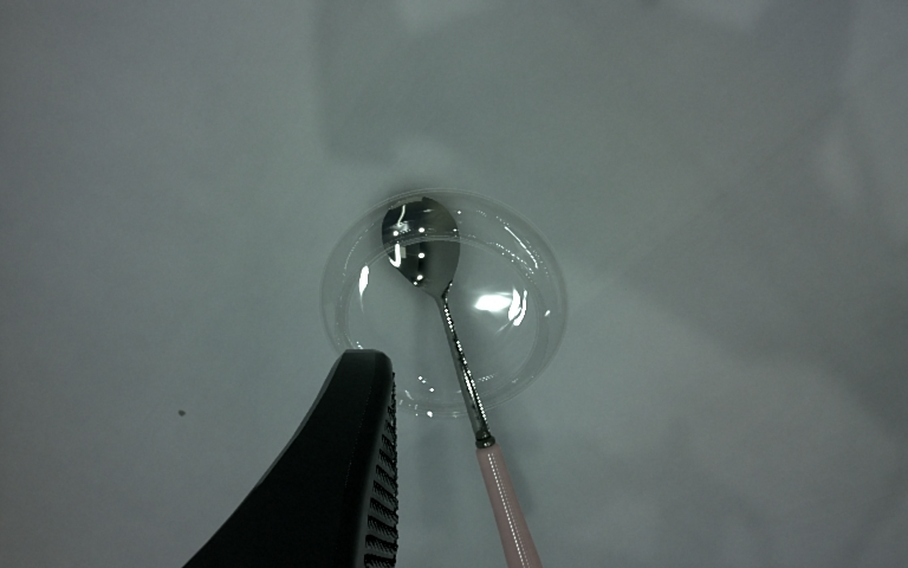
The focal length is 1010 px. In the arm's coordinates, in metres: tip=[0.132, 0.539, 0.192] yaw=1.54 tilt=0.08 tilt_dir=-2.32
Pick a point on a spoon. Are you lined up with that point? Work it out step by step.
Spoon: pixel (426, 257)
Going straight down, the gripper lands at: (625, 10)
Gap right in the image ≈ -0.066 m
Gap up in the image ≈ -0.084 m
Image right, in the arm's axes = (cos(yaw), sin(yaw)) = (cos(1.54), sin(1.54)) = (0.031, 1.000)
Image up, in the arm's axes = (-sin(yaw), cos(yaw)) = (-1.000, 0.031)
Move = gap right × image right + gap up × image up = -0.066 × (0.031, 1.000) + (-0.084) × (-1.000, 0.031) = (0.082, -0.069) m
New position = tip + move = (0.132, 0.539) + (0.082, -0.069) = (0.214, 0.470) m
Distance to move = √(0.082² + (-0.069)²) = 0.107 m
Lined up (within 0.02 m)? 0.107 ≥ 0.02, so no
